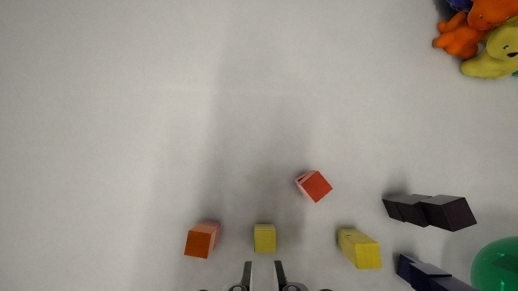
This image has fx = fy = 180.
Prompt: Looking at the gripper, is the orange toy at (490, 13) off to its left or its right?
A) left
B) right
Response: B

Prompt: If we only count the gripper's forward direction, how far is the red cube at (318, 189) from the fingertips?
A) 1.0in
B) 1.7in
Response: B

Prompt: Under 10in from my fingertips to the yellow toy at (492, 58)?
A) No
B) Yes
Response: A

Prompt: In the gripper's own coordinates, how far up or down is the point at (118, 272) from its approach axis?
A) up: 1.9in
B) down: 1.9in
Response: B

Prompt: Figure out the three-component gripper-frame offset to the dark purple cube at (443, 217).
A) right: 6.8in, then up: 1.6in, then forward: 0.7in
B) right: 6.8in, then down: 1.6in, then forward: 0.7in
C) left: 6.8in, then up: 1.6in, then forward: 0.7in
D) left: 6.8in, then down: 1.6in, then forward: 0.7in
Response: A

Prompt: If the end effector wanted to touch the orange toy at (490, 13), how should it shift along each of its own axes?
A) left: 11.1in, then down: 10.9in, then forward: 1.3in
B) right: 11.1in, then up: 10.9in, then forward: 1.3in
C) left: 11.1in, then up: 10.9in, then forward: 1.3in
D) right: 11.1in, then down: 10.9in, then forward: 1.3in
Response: B

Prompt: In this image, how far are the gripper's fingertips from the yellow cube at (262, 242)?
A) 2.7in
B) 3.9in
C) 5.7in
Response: A

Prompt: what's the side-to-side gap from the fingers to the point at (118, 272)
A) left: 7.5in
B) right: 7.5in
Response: A

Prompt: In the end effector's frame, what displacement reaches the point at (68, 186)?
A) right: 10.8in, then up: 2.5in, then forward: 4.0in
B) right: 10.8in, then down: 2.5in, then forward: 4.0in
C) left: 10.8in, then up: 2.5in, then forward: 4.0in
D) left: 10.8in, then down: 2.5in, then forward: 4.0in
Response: C

